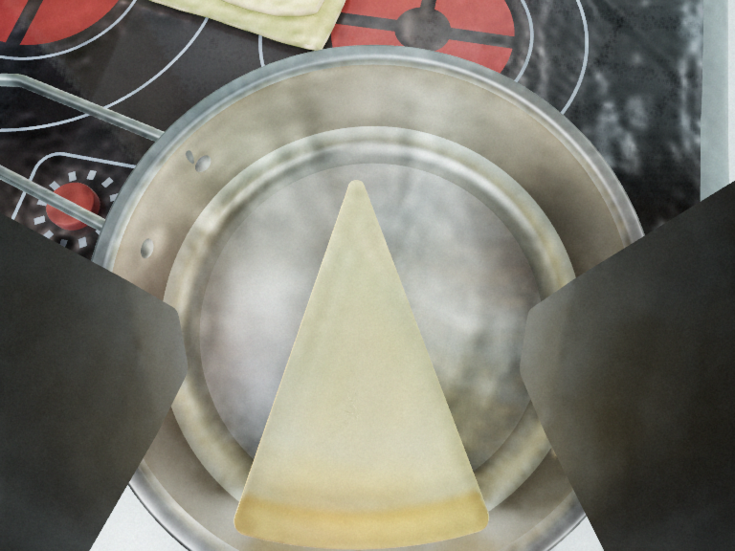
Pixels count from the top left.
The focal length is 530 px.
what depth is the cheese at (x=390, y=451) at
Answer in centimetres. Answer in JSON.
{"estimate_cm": 7.5}

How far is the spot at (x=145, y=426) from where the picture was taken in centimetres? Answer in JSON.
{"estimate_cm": 7.0}

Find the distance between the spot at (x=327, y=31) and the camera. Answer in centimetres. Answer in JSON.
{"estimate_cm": 14.5}

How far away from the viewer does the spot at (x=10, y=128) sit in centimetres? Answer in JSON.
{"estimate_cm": 14.2}

